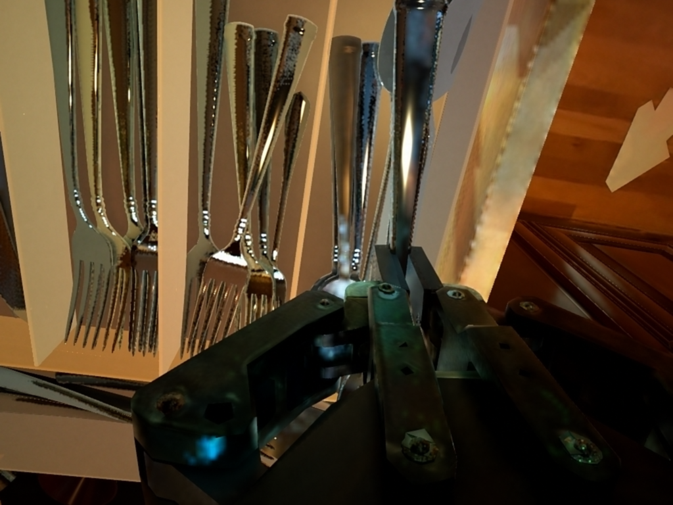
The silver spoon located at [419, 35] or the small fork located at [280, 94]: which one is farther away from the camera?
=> The small fork
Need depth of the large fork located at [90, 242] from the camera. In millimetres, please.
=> 265 mm
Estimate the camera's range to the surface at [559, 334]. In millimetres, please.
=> 111 mm
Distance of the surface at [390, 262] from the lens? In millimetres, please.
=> 150 mm
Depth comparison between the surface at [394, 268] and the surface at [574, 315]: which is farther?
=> The surface at [394, 268]
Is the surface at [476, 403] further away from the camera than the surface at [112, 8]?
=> No
